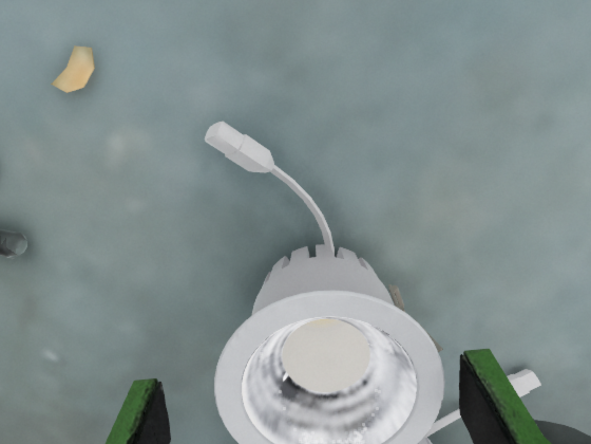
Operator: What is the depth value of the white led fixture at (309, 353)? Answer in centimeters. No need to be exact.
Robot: 15
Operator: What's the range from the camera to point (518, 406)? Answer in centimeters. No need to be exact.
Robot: 11
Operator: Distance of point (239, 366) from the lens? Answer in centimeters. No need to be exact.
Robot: 13
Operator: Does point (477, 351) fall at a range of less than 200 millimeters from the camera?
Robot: Yep
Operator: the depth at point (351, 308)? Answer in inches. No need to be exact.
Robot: 5
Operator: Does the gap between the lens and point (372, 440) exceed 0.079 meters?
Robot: Yep
